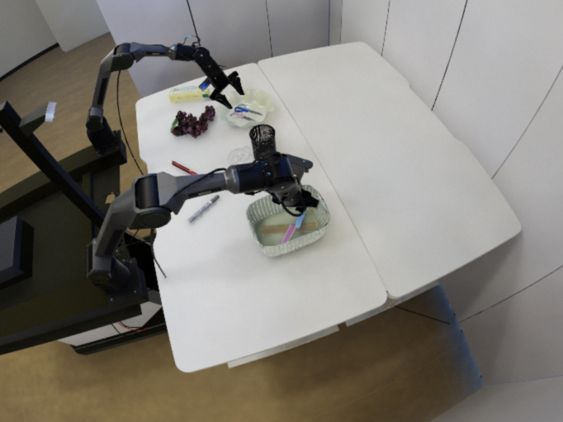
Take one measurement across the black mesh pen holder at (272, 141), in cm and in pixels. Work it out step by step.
Real size ≈ 7.8 cm
Edge pixels: (250, 142), (274, 137)
Apparent size = √((274 − 250)² + (142 − 137)²) = 25 px
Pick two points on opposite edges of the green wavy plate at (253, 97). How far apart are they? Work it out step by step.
Real size ≈ 20.1 cm
Edge pixels: (219, 114), (272, 101)
Apparent size = √((272 − 219)² + (114 − 101)²) = 55 px
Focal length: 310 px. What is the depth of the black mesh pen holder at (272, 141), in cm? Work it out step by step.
Distance from the camera = focal length × real size ÷ apparent size = 310 × 7.8 ÷ 25 = 96.7 cm
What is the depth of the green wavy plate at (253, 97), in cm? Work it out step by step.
Distance from the camera = focal length × real size ÷ apparent size = 310 × 20.1 ÷ 55 = 113.3 cm
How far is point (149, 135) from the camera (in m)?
1.184
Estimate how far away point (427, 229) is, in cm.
84.8
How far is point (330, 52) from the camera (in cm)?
132.6
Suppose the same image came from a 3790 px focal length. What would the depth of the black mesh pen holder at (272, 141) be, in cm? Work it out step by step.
Distance from the camera = focal length × real size ÷ apparent size = 3790 × 7.8 ÷ 25 = 1182.5 cm
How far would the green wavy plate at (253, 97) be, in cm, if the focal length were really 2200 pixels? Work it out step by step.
Distance from the camera = focal length × real size ÷ apparent size = 2200 × 20.1 ÷ 55 = 804.0 cm
